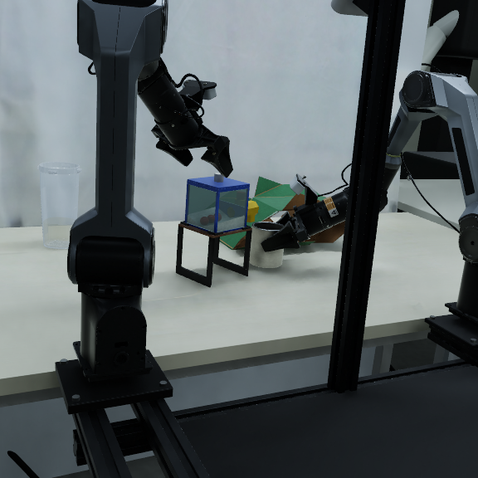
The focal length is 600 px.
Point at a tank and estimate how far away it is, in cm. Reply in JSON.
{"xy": [231, 202], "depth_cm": 111.5}
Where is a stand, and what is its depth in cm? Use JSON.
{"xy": [181, 270], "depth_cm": 116.7}
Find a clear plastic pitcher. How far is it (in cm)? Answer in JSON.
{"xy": [58, 201], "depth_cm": 122.3}
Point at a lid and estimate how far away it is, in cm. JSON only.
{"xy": [215, 182], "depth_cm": 112.7}
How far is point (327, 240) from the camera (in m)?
1.42
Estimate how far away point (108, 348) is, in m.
0.69
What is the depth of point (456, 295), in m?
1.20
